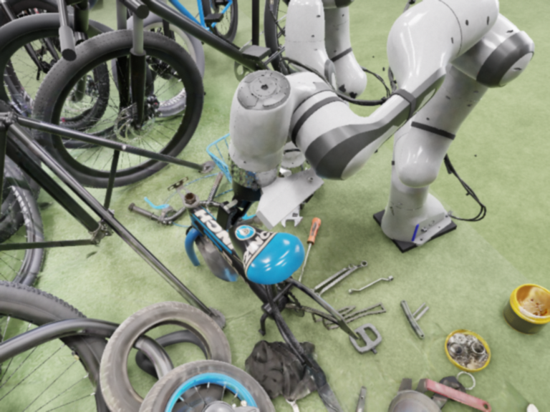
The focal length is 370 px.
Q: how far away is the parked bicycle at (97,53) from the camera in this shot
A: roughly 111 centimeters
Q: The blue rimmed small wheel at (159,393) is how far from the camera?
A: roughly 80 centimeters
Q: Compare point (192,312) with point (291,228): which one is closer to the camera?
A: point (192,312)
